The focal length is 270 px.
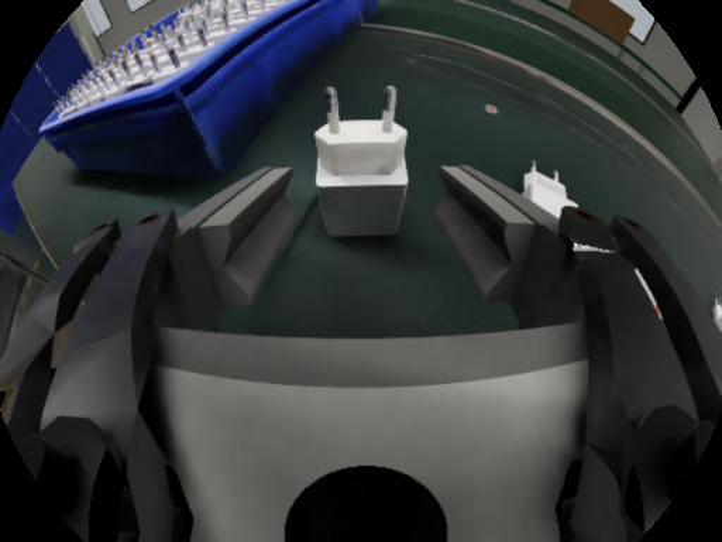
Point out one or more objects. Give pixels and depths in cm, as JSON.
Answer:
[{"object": "white charger", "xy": [360, 155], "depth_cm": 9.3}, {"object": "blue plastic tray", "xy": [198, 69], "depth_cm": 8.6}]

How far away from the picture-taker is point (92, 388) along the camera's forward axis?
0.011m

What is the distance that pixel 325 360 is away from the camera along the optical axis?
0.021m

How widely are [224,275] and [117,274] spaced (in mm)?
33

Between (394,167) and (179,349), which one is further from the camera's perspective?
(394,167)

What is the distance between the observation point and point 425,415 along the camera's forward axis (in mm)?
16

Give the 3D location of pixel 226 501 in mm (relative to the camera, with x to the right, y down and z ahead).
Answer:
(-8, 14, 10)

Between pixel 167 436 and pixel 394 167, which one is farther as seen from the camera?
pixel 394 167

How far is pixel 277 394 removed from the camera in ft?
0.058

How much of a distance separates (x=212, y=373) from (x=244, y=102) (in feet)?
0.595

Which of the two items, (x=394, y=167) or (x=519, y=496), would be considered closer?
(x=519, y=496)

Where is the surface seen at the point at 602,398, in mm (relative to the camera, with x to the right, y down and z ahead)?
(17, 9, 12)

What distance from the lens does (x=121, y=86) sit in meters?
0.101

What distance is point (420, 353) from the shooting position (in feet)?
0.070

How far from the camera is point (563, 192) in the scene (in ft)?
0.432

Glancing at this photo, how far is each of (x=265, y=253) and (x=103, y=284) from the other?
2.05 inches

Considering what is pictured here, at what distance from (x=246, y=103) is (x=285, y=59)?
0.061 metres

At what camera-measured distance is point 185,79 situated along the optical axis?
84 millimetres
